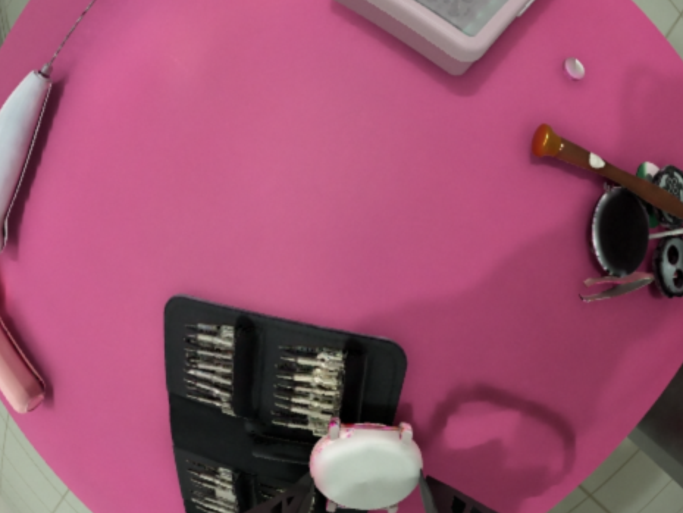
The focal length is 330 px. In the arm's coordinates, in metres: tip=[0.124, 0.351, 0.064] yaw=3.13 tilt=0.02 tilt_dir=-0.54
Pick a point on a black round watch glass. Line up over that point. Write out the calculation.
Black round watch glass: at (614, 206)
Where the gripper would land: (368, 434)
Gap right in the image ≈ 0.107 m
Gap up in the image ≈ 0.100 m
Image right, in the arm's axes = (cos(yaw), sin(yaw)) = (cos(3.13), sin(3.13)) = (-1.000, 0.012)
Image up, in the arm's axes = (-sin(yaw), cos(yaw)) = (-0.012, -1.000)
Move = gap right * image right + gap up * image up = 0.107 * (-1.000, 0.012) + 0.100 * (-0.012, -1.000) = (-0.108, -0.099) m
Goal = tip + move = (0.124, 0.351) + (-0.108, -0.099) = (0.016, 0.252) m
Distance to move = sqrt((-0.108)^2 + (-0.099)^2) = 0.147 m
Lined up before the move (within 0.02 m)? 0.147 >= 0.02, so no
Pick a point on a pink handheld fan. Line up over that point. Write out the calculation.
Pink handheld fan: at (24, 377)
Where the gripper would land: (368, 434)
Gap right in the image ≈ -0.222 m
Gap up in the image ≈ -0.002 m
Image right, in the arm's axes = (cos(yaw), sin(yaw)) = (cos(3.13), sin(3.13)) = (-1.000, 0.012)
Image up, in the arm's axes = (-sin(yaw), cos(yaw)) = (-0.012, -1.000)
Move = gap right * image right + gap up * image up = -0.222 * (-1.000, 0.012) + (-0.002) * (-0.012, -1.000) = (0.222, -0.001) m
Goal = tip + move = (0.124, 0.351) + (0.222, -0.001) = (0.346, 0.350) m
Distance to move = sqrt(0.222^2 + (-0.001)^2) = 0.222 m
Lined up before the move (within 0.02 m)? 0.222 >= 0.02, so no
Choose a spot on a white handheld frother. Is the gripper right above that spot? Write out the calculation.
White handheld frother: at (15, 116)
Where the gripper would land: (368, 434)
Gap right in the image ≈ -0.198 m
Gap up in the image ≈ 0.156 m
Image right, in the arm's axes = (cos(yaw), sin(yaw)) = (cos(3.13), sin(3.13)) = (-1.000, 0.012)
Image up, in the arm's axes = (-sin(yaw), cos(yaw)) = (-0.012, -1.000)
Move = gap right * image right + gap up * image up = -0.198 * (-1.000, 0.012) + 0.156 * (-0.012, -1.000) = (0.196, -0.158) m
Goal = tip + move = (0.124, 0.351) + (0.196, -0.158) = (0.320, 0.193) m
Distance to move = sqrt(0.196^2 + (-0.158)^2) = 0.252 m
Lined up (within 0.02 m)? 0.252 >= 0.02, so no
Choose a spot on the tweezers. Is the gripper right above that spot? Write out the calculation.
Tweezers: at (644, 277)
Where the gripper would land: (368, 434)
Gap right in the image ≈ 0.129 m
Gap up in the image ≈ 0.069 m
Image right, in the arm's axes = (cos(yaw), sin(yaw)) = (cos(3.13), sin(3.13)) = (-1.000, 0.012)
Image up, in the arm's axes = (-sin(yaw), cos(yaw)) = (-0.012, -1.000)
Move = gap right * image right + gap up * image up = 0.129 * (-1.000, 0.012) + 0.069 * (-0.012, -1.000) = (-0.130, -0.067) m
Goal = tip + move = (0.124, 0.351) + (-0.130, -0.067) = (-0.006, 0.284) m
Distance to move = sqrt((-0.130)^2 + (-0.067)^2) = 0.146 m
Lined up (within 0.02 m)? 0.146 >= 0.02, so no
